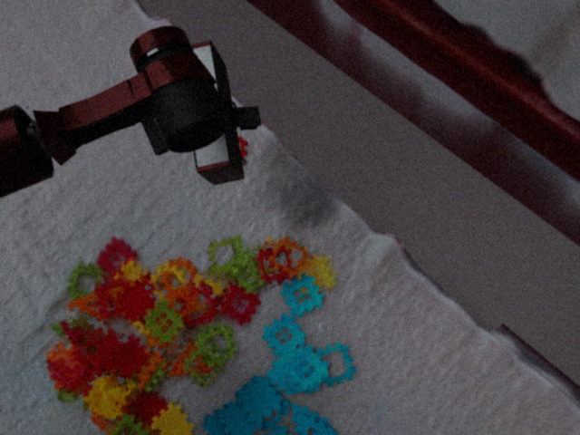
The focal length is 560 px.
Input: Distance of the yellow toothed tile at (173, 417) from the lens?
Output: Roughly 809 mm
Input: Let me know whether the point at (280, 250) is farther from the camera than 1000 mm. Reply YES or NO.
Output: NO
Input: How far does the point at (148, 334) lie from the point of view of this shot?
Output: Roughly 836 mm
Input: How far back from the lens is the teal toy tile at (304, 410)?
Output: Roughly 796 mm
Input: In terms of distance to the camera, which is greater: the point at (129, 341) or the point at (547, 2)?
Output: The point at (547, 2)
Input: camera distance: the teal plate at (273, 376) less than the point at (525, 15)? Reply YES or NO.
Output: YES
